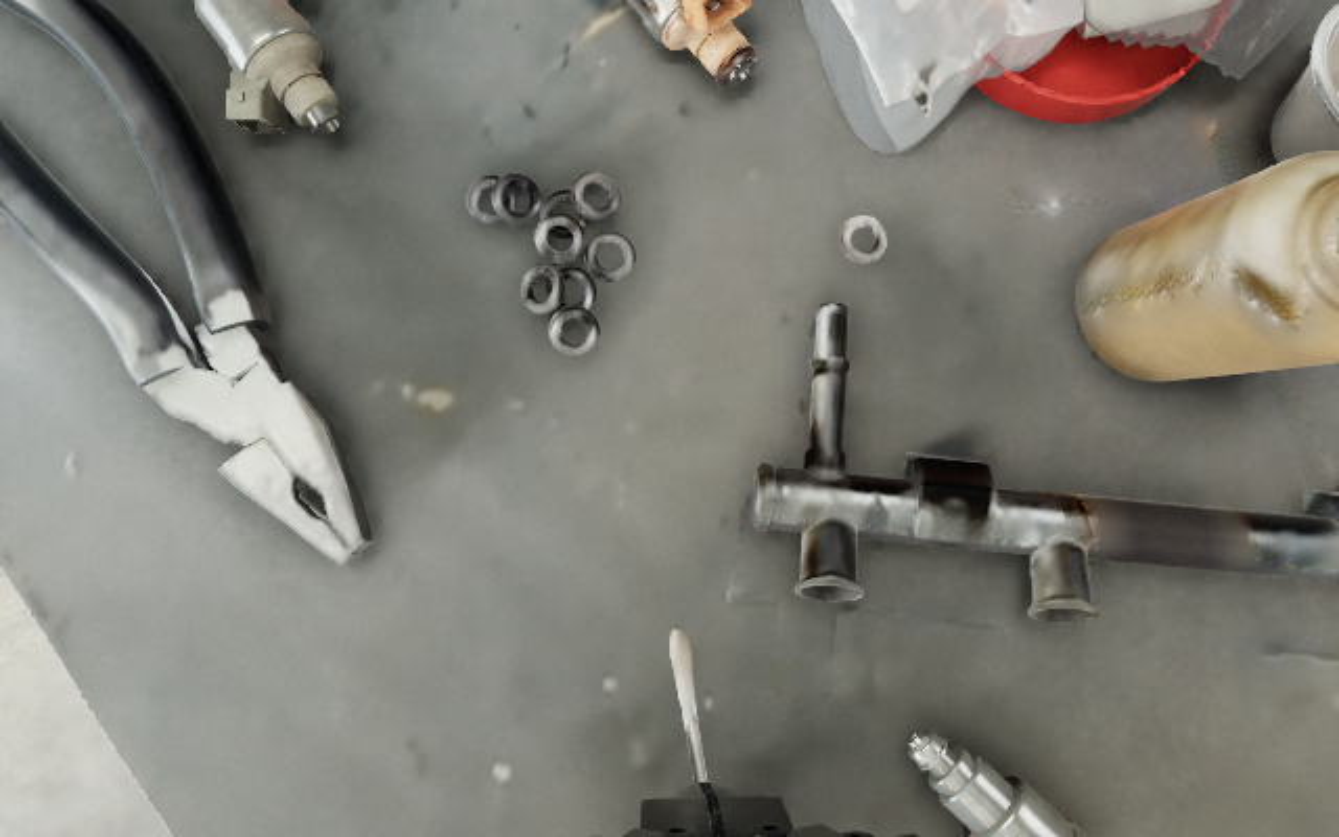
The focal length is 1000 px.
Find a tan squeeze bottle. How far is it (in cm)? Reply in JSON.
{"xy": [1176, 296], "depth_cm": 24.2}
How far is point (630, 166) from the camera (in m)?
0.298
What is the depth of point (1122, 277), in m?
0.268
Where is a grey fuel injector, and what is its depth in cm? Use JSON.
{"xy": [262, 34], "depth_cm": 27.1}
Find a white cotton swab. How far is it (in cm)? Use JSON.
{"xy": [678, 664], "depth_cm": 21.8}
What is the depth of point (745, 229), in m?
0.297
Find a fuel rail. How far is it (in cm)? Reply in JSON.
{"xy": [1057, 536], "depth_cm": 27.3}
